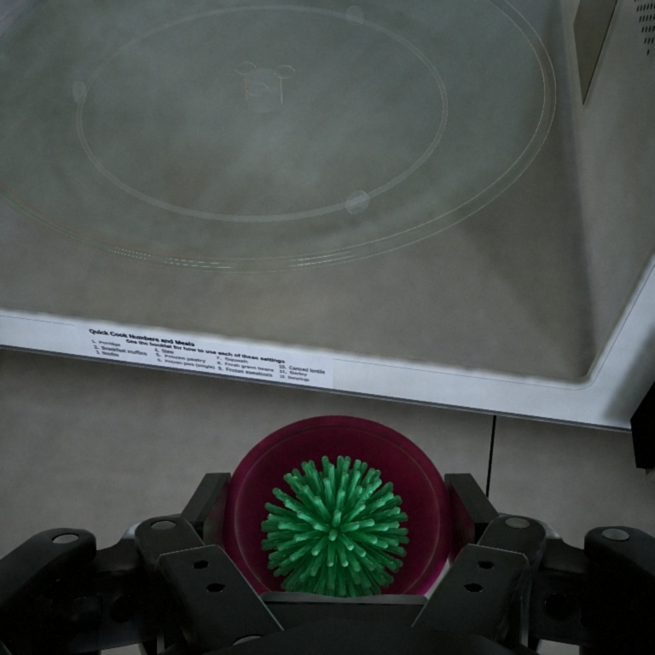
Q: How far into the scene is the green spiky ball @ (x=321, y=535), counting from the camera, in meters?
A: 0.181 meters.
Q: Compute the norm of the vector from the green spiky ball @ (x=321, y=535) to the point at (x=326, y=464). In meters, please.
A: 0.018 meters.
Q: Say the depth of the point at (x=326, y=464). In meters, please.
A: 0.187 meters.
